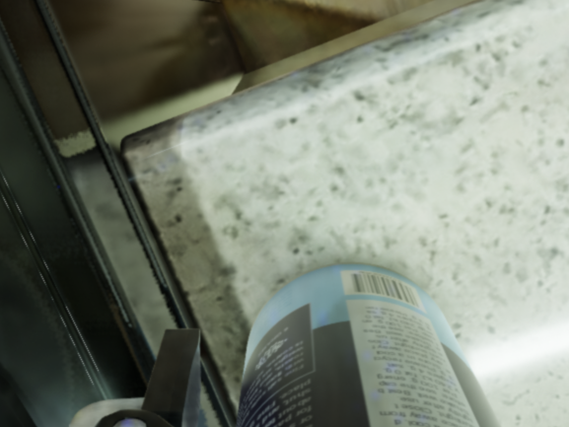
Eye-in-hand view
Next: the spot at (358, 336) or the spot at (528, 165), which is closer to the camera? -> The spot at (358, 336)
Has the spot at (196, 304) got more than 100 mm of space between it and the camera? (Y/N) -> Y
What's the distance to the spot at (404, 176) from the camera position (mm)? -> 274 mm
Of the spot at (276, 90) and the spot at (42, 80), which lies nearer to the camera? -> The spot at (42, 80)
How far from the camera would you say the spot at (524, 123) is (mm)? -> 269 mm
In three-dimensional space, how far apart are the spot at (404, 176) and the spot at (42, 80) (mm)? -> 133 mm
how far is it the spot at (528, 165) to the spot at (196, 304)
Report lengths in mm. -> 138 mm
